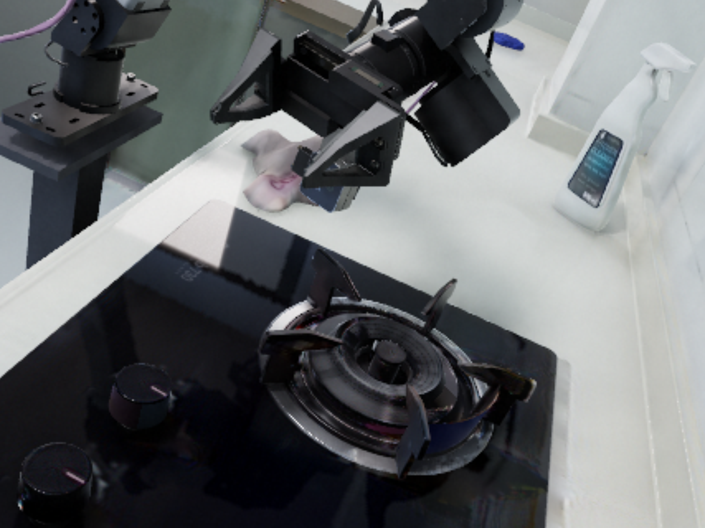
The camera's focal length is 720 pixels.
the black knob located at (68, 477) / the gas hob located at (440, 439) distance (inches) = 10.7
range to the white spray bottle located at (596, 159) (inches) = 41.0
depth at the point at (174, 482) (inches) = 18.8
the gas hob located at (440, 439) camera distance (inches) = 21.7
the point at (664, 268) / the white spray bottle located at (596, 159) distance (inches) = 7.8
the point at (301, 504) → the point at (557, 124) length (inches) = 39.5
